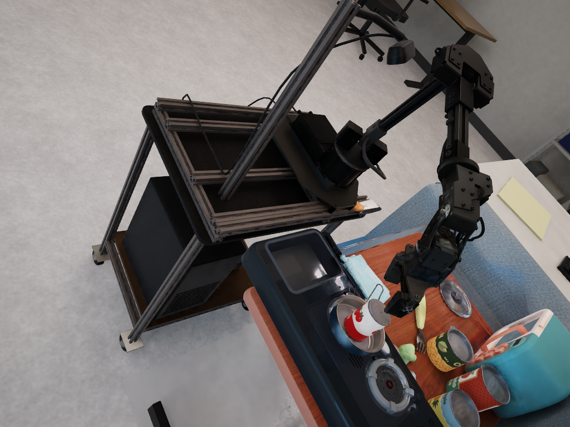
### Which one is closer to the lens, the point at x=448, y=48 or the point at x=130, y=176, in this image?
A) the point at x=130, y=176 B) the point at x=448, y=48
B) the point at x=448, y=48

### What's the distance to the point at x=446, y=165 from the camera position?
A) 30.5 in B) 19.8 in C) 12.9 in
B) 19.8 in

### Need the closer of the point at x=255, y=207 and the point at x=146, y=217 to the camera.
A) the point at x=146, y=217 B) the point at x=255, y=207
B) the point at x=255, y=207

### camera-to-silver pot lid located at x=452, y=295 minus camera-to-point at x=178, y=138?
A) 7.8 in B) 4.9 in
B) 4.9 in

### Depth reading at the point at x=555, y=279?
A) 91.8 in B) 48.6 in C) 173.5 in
B) 48.6 in

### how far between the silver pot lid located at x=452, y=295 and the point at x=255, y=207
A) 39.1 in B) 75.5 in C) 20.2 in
C) 20.2 in

